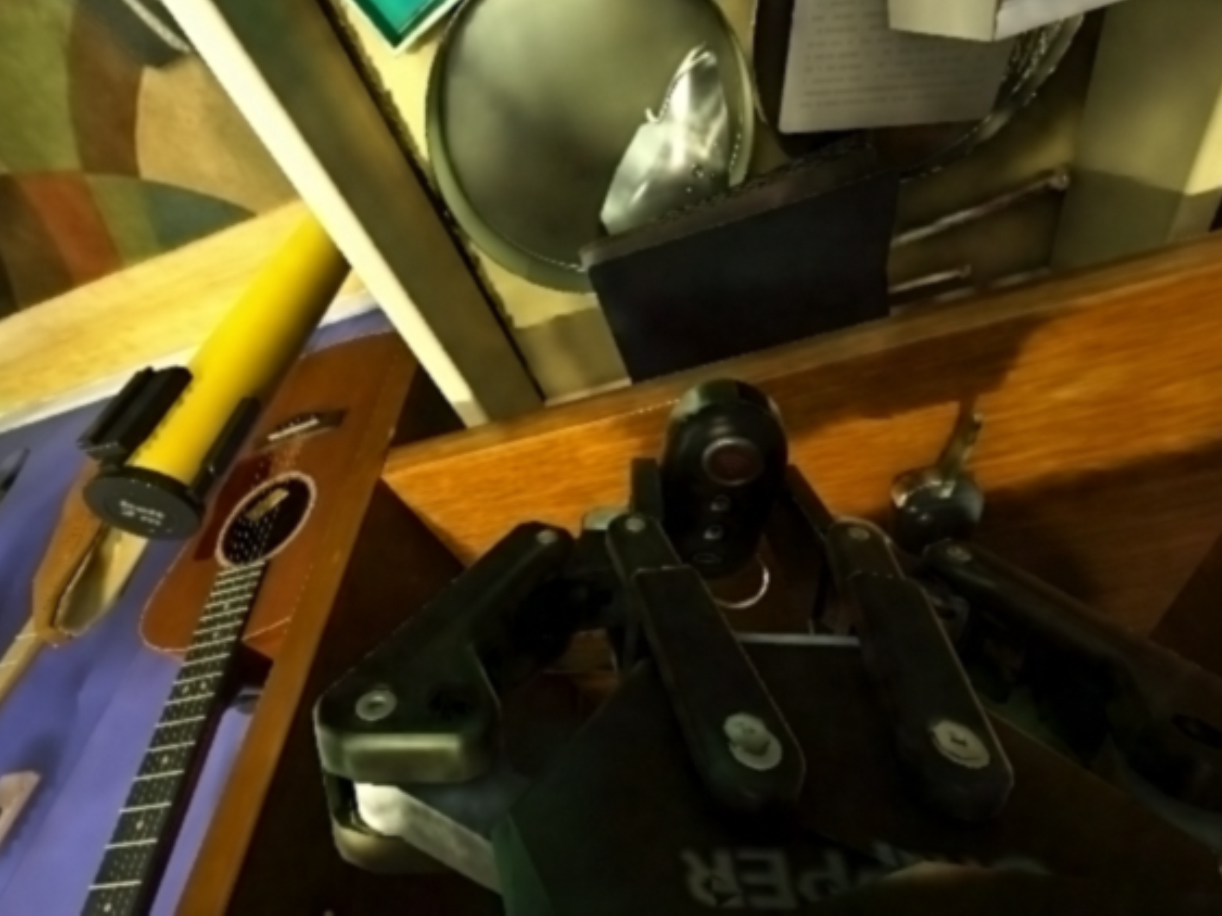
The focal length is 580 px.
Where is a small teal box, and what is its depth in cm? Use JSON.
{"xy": [383, 14], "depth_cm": 21.9}
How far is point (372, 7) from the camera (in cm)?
21.4
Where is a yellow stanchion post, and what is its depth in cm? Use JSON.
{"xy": [163, 469], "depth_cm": 36.9}
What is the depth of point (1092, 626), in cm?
9.8
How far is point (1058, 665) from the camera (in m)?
0.099
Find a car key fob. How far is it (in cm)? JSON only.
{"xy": [741, 474], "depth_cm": 14.4}
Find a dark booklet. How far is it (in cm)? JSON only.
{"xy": [775, 278], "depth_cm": 25.0}
